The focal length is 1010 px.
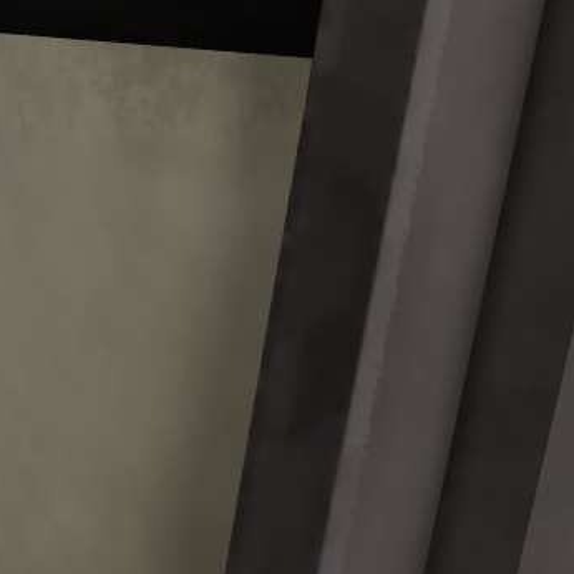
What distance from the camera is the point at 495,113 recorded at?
0.141 meters

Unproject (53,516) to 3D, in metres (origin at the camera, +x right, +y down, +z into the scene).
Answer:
(-0.296, 0.293, 1.394)

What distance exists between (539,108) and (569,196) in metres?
0.014

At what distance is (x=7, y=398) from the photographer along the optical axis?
4.712ft

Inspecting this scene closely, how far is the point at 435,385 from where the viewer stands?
15.3 centimetres

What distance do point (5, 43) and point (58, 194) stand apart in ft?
0.727

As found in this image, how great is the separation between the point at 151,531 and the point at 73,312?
285mm

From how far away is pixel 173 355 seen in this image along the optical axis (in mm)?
1204

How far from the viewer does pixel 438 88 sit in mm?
129

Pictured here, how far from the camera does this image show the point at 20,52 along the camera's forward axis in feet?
4.375

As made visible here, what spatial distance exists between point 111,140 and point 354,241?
3.721 ft

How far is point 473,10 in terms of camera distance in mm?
129

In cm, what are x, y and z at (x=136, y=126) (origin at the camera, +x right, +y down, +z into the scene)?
(-17.5, -18.9, 120.1)

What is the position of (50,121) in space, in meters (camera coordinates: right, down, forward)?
(-0.296, -0.211, 1.308)

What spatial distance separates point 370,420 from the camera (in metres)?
0.142

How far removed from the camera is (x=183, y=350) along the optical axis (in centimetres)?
119.2
